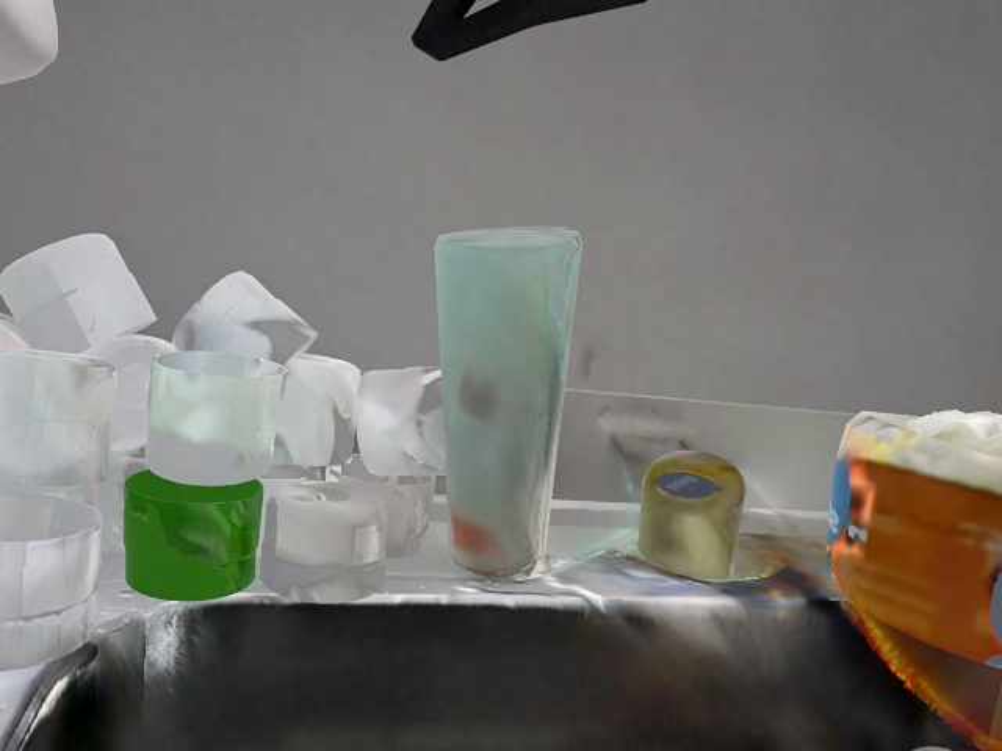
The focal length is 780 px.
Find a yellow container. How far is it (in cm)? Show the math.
Pixel: (695, 501)
Endpoints: (681, 573), (698, 450)
Span in the image = sqrt((698 - 681)**2 + (573 - 450)**2) = 124 px
Physical span ~ 7.5 cm
Depth = focal length * physical span / span in the image = 780 * 7.5 / 124 = 47.2 cm
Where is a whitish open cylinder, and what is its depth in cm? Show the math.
Pixel: (209, 441)
Endpoints: (147, 413), (278, 425)
Span in the image = sqrt((278 - 147)**2 + (425 - 413)**2) = 132 px
Physical span ~ 6.0 cm
Depth = focal length * physical span / span in the image = 780 * 6.0 / 132 = 35.5 cm
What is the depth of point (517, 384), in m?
0.388
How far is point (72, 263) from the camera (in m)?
0.387
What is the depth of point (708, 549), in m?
0.454
